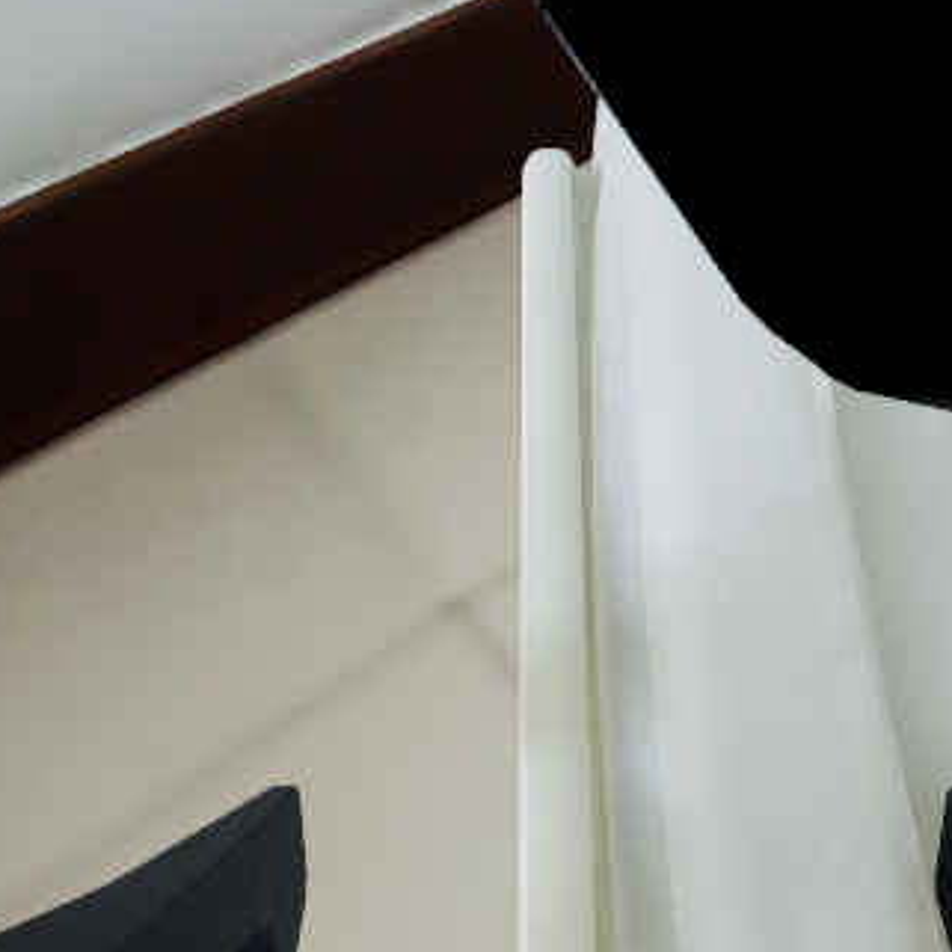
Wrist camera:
Distance from the fingertips to point (603, 499): 4.5cm.
Right now, point (837, 499) is 5.3cm from the gripper tips.
